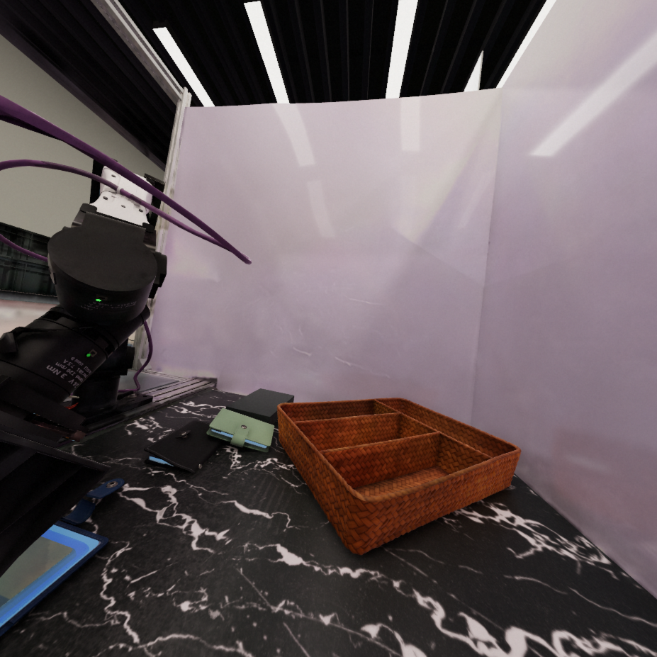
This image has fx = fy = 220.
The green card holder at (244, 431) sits 37.6 cm from the camera.
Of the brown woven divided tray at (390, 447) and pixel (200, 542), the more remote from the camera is the brown woven divided tray at (390, 447).
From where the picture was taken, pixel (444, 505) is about 29.7 cm away.
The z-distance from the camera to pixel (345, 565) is 22.3 cm.
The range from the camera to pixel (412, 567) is 23.4 cm.
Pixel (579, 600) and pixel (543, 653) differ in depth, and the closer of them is pixel (543, 653).
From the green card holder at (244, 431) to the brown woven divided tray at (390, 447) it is 23.3 cm.
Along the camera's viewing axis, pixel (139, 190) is 30.9 cm out.
